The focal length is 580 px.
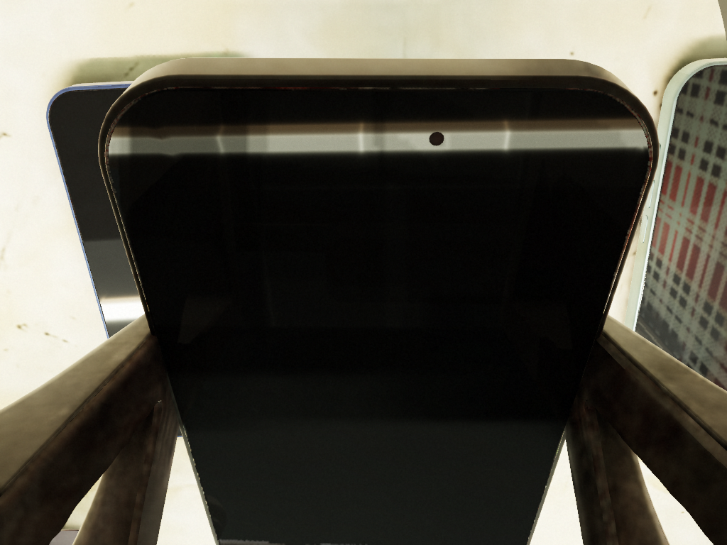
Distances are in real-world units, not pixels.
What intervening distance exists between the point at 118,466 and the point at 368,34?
0.156 metres

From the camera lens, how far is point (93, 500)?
0.093 meters

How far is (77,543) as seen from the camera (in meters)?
0.089

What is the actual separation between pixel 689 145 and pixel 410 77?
0.173 m

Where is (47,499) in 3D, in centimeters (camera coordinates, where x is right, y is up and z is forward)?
(-3.2, -2.3, 6.0)

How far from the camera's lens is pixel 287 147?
0.072 m

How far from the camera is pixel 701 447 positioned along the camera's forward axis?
0.063 metres

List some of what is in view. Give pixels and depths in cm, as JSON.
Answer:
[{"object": "black smartphone", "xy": [353, 343], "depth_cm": 9.2}]

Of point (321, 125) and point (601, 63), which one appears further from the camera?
point (601, 63)

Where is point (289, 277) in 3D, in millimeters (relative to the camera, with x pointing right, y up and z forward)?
(-11, -1, 84)

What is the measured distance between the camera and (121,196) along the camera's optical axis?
0.077 metres

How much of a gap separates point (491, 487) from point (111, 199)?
88mm

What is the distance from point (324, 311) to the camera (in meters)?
0.088

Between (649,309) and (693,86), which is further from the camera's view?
(649,309)

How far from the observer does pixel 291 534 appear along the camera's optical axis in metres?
0.128

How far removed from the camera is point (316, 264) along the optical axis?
0.083 metres

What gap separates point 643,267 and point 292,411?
0.171 meters

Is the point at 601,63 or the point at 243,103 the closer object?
the point at 243,103
